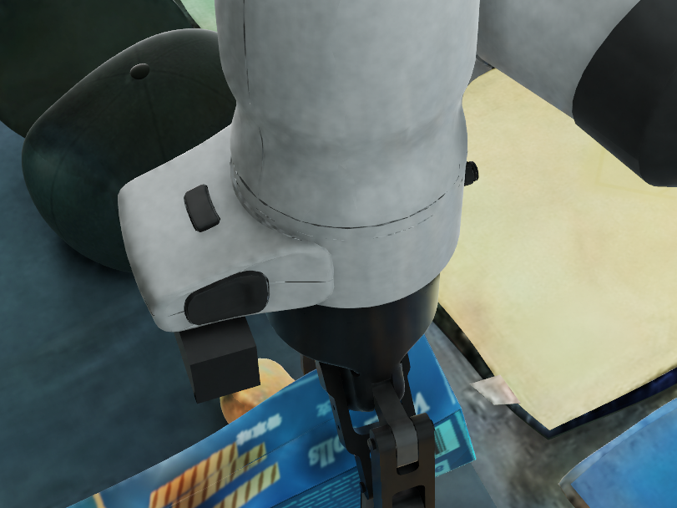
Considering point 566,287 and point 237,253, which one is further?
point 566,287

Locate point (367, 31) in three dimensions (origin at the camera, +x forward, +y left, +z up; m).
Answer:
(0.356, -0.009, 0.066)

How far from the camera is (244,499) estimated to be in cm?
57.5

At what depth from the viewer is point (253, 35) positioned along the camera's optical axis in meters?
0.371

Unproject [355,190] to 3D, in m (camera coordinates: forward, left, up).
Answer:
(0.410, -0.006, 0.021)

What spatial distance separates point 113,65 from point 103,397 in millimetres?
209

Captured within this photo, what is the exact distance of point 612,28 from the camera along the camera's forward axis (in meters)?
0.376

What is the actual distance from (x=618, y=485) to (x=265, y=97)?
34.7 cm

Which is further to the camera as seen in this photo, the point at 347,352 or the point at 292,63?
the point at 347,352

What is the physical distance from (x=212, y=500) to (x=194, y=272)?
18.5cm

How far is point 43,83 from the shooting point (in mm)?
808

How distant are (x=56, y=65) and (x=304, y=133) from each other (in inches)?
18.61

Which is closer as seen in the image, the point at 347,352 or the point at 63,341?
the point at 347,352

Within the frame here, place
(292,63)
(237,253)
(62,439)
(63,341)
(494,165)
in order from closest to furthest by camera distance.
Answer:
(292,63)
(237,253)
(62,439)
(63,341)
(494,165)

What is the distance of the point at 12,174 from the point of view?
2.771ft

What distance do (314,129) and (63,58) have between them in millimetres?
479

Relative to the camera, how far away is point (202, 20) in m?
0.940

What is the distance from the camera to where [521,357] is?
2.274 feet

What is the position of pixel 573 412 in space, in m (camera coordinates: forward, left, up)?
(0.663, -0.130, -0.088)

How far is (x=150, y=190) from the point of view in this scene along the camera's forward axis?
462mm

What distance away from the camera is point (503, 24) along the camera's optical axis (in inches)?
16.09

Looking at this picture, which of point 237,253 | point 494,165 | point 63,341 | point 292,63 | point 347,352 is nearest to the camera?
point 292,63

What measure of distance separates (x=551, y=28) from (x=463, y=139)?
0.191 feet
